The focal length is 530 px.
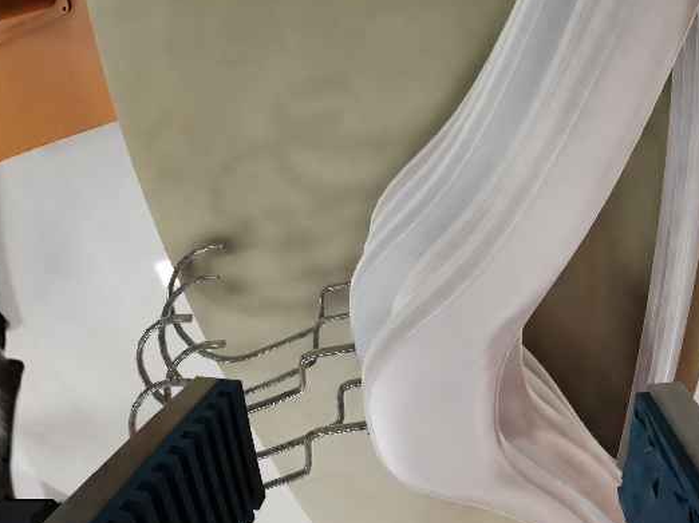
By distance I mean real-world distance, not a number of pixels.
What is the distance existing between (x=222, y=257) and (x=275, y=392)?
88 mm

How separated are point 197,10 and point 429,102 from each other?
0.322 feet

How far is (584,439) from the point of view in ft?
0.734

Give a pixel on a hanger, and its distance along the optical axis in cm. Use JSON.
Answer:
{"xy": [443, 328], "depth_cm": 15.3}

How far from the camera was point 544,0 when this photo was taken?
132 mm

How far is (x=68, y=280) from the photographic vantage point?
1247mm

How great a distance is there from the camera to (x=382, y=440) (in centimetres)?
18.1

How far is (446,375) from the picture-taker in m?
0.163

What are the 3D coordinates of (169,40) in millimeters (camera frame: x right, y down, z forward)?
(-73, -83, 187)

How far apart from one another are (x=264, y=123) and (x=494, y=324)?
0.392ft

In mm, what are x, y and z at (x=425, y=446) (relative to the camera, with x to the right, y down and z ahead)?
(25, 67, 183)

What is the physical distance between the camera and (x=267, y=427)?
0.988ft

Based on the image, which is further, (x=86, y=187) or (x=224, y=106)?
(x=86, y=187)

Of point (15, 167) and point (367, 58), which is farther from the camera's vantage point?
point (15, 167)

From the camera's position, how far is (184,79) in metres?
0.196

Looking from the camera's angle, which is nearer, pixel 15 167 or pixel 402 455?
pixel 402 455

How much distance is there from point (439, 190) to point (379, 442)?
90 millimetres

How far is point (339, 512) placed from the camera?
1.163ft
